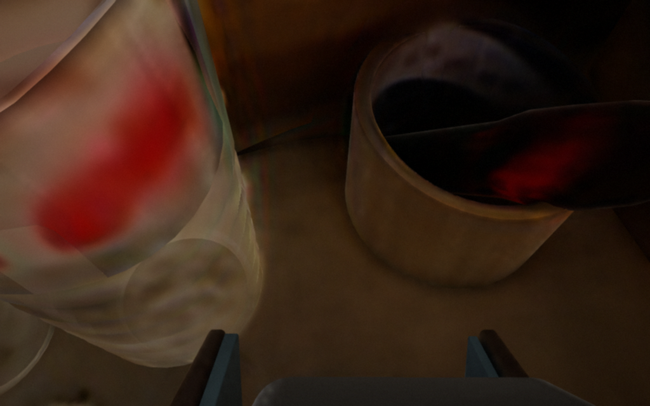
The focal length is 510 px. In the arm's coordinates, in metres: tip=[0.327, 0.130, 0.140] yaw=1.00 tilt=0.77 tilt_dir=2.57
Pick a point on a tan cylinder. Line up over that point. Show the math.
Tan cylinder: pixel (482, 254)
Spot straight below the gripper: (343, 400)
Gap right in the picture ~ 0.045 m
Gap up in the picture ~ 0.042 m
Picture right, in the arm's axes = (cos(yaw), sin(yaw)) = (cos(1.00), sin(1.00)) = (0.540, 0.841)
Picture up, in the arm's axes = (-sin(yaw), cos(yaw)) = (-0.841, 0.540)
Move = gap right * picture right + gap up * picture up = 0.045 * (0.540, 0.841) + 0.042 * (-0.841, 0.540) = (-0.011, 0.061) m
New position = tip + move = (0.327, 0.130) + (-0.011, 0.061) = (0.316, 0.191) m
Distance to move = sqrt((-0.011)**2 + 0.061**2) = 0.062 m
Lined up before moving (within 0.02 m)? 0.062 >= 0.02, so no
